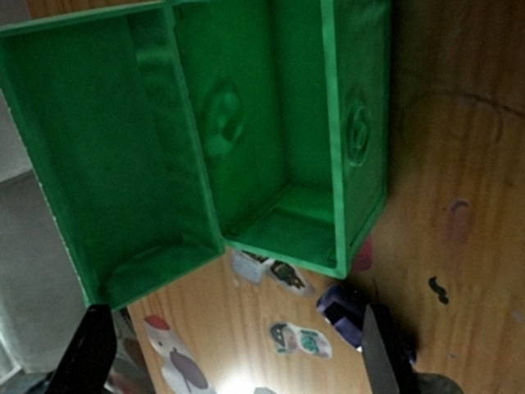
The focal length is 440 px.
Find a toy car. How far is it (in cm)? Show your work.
Position in the image: (348, 316)
Edges: (334, 329), (363, 303)
Apparent size = sqrt((363 - 334)^2 + (329 - 303)^2) = 39 px
True size: about 2.8 cm
Depth = focal length * true size / apparent size = 440 * 2.8 / 39 = 31.6 cm
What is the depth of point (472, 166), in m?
0.227
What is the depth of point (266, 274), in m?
0.356
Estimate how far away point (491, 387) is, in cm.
28.6
